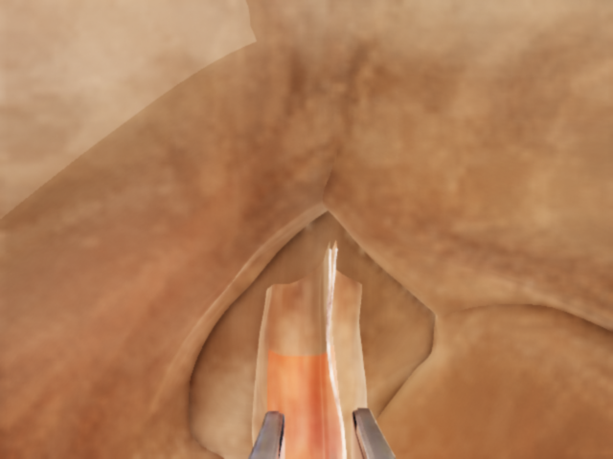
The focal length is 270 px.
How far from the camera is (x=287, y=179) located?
12.5 centimetres

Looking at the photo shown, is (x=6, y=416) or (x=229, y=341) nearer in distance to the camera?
(x=6, y=416)

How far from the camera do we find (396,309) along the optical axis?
0.248 metres

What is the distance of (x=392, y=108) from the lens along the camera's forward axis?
0.072 metres

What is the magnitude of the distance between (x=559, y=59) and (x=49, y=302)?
0.128 meters

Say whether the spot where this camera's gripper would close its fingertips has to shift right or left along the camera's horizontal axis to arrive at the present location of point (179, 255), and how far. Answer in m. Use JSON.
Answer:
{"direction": "left", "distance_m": 0.065}

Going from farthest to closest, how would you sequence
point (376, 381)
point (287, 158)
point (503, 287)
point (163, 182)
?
point (376, 381) > point (503, 287) > point (287, 158) > point (163, 182)

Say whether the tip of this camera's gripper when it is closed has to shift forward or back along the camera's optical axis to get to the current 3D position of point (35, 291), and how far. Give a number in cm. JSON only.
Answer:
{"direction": "back", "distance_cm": 2.8}

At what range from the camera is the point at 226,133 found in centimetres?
7.9

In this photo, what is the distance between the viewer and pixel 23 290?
2.58 inches

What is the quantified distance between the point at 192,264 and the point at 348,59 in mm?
118

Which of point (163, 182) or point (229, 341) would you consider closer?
point (163, 182)

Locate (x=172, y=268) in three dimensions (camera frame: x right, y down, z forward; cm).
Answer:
(-6.4, 1.8, 12.8)

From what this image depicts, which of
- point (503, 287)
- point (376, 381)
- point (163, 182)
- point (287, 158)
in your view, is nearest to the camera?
point (163, 182)

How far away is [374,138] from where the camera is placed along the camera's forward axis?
86 mm

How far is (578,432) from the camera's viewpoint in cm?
11.0

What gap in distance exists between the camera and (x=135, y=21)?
36 millimetres

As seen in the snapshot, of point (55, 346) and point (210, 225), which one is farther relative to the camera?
point (210, 225)

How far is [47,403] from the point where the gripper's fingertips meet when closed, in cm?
10.1

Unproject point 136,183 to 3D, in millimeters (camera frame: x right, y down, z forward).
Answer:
(-44, -12, 70)

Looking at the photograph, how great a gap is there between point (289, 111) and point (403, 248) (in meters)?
0.100

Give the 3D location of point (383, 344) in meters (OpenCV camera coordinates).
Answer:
(0.070, 0.104, 0.243)

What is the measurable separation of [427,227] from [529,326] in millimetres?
94

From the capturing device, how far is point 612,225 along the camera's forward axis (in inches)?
2.58

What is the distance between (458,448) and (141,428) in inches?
7.59

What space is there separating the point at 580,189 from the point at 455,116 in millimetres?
34

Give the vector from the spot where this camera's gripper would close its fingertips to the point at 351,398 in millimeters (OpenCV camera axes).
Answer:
(14, 1, 22)
